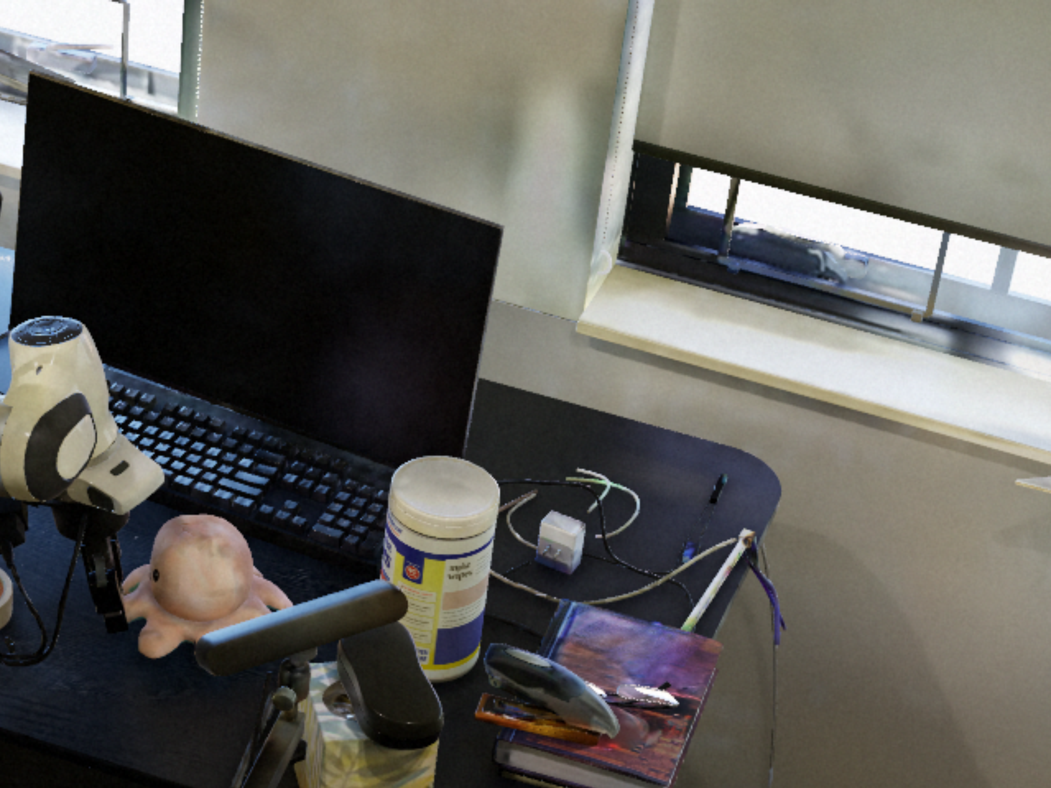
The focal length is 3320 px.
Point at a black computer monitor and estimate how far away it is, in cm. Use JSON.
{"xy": [242, 318], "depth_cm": 347.1}
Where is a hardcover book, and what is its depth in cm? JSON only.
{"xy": [650, 782], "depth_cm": 317.3}
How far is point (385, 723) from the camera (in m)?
3.029
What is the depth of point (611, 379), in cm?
384.3
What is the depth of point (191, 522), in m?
3.314
